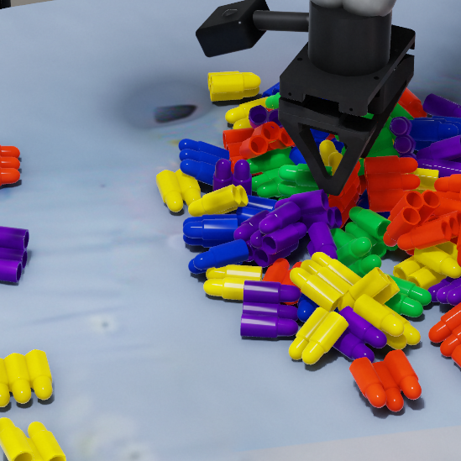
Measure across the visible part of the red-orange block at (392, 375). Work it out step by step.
Real size ≈ 3.8 cm
Edge pixels: (361, 393), (411, 366)
Size in pixels = sqrt((411 - 361)^2 + (393 - 366)^2) = 57 px
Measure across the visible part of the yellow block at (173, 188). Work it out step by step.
Real size ≈ 2.9 cm
Edge pixels: (161, 196), (194, 178)
Size in pixels = sqrt((194 - 161)^2 + (196 - 178)^2) = 38 px
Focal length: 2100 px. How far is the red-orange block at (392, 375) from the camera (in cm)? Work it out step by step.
Distance from the camera = focal length * real size / size in pixels = 2100 * 3.8 / 57 = 140.0 cm
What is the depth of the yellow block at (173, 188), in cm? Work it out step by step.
Distance from the camera = focal length * real size / size in pixels = 2100 * 2.9 / 38 = 160.3 cm
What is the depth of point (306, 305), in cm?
142.8
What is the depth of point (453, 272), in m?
1.445
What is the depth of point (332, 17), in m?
1.419
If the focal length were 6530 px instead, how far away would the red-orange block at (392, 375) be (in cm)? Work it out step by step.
Distance from the camera = focal length * real size / size in pixels = 6530 * 3.8 / 57 = 435.3 cm
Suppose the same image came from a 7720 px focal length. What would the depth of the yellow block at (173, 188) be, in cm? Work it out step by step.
Distance from the camera = focal length * real size / size in pixels = 7720 * 2.9 / 38 = 589.2 cm
